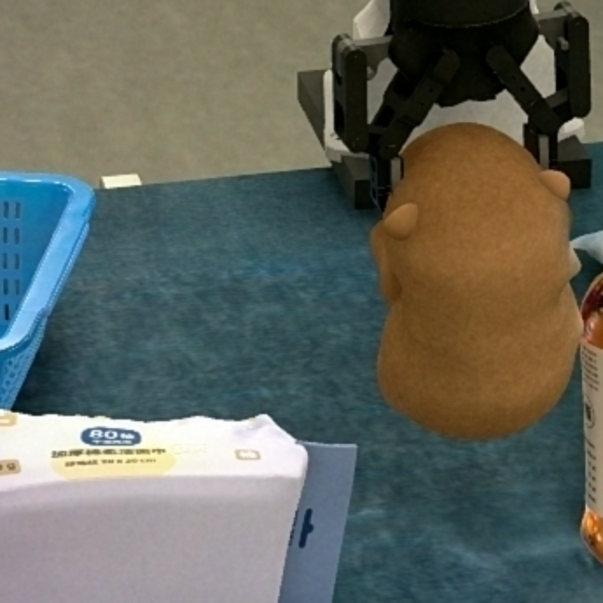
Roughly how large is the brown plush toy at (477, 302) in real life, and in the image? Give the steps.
Real size ~ 17.6 cm
Edge pixels: (468, 122), (485, 438)
Size in the image = sqrt((485 - 468)**2 + (438 - 122)**2) = 316 px
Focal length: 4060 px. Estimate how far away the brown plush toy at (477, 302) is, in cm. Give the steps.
Depth = focal length * real size / size in the image = 4060 * 17.6 / 316 = 226.1 cm
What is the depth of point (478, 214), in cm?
215.3
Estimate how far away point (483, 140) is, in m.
2.178
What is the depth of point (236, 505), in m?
2.237
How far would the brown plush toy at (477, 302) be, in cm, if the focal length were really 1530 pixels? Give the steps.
Depth = focal length * real size / size in the image = 1530 * 17.6 / 316 = 85.2 cm
